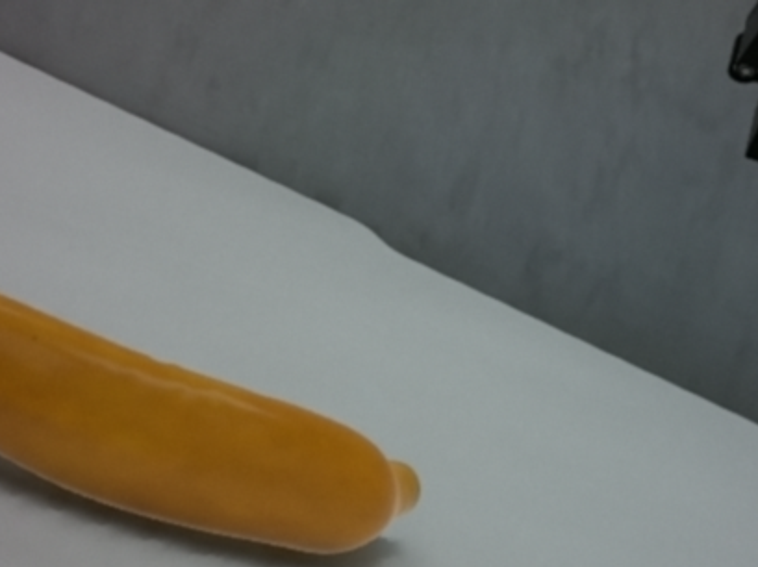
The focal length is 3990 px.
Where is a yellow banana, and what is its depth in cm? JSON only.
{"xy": [167, 445], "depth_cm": 101.3}
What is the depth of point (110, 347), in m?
1.024
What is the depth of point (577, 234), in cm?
161.0
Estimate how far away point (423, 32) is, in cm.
167.2
